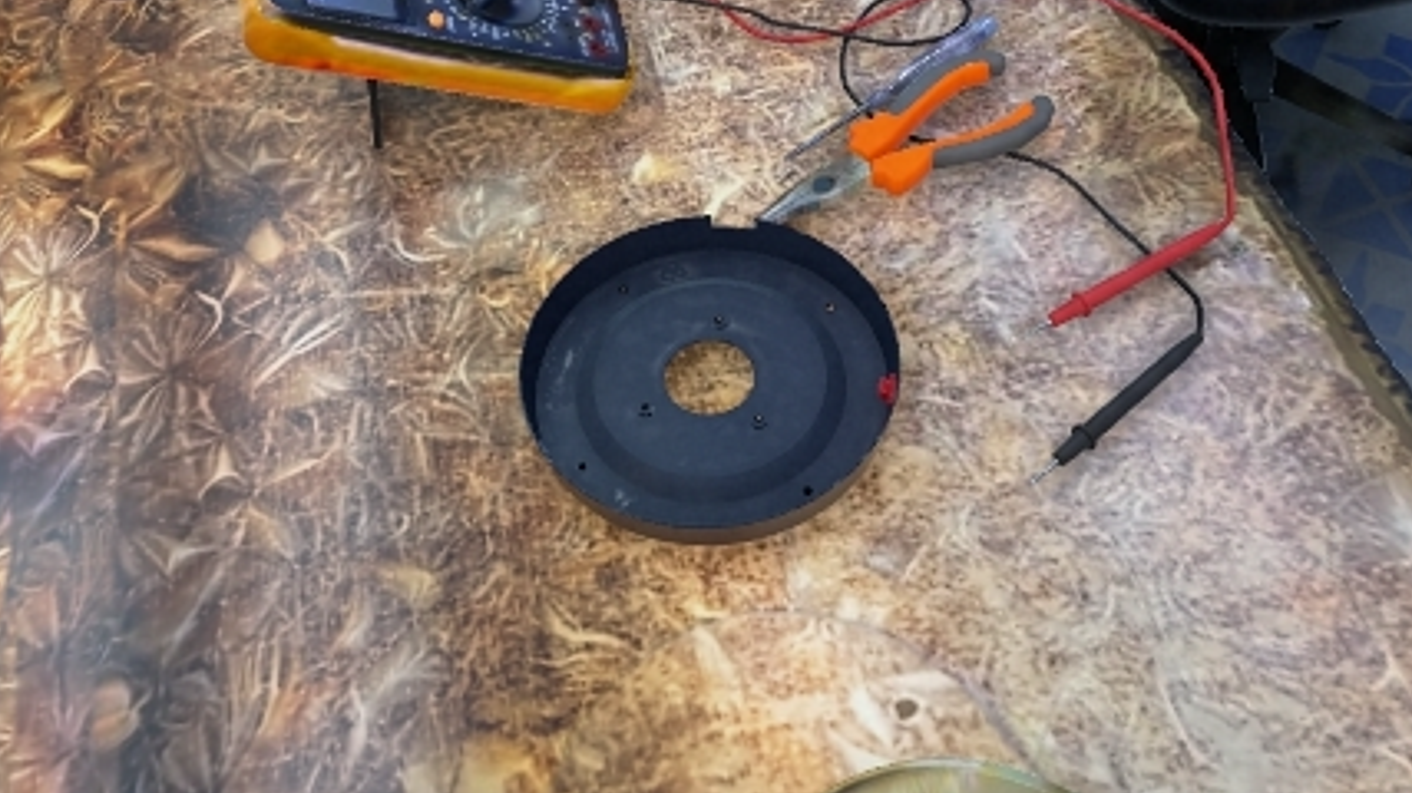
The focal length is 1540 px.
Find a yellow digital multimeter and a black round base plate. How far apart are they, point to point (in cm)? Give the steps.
Yellow digital multimeter: at (385, 11), depth ~ 69.3 cm
Black round base plate: at (567, 365), depth ~ 65.4 cm
Gap in the image plane ~ 17.6 cm
Depth gap = 69.3 - 65.4 = 3.9 cm
Distance = sqrt(gap in the image plane**2 + depth gap**2) = sqrt(17.6**2 + 3.9**2) = 18.0 cm
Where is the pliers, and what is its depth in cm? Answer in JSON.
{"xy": [825, 186], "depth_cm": 69.5}
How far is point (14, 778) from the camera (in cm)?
55.8
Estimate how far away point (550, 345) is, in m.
0.662
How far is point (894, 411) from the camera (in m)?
0.625
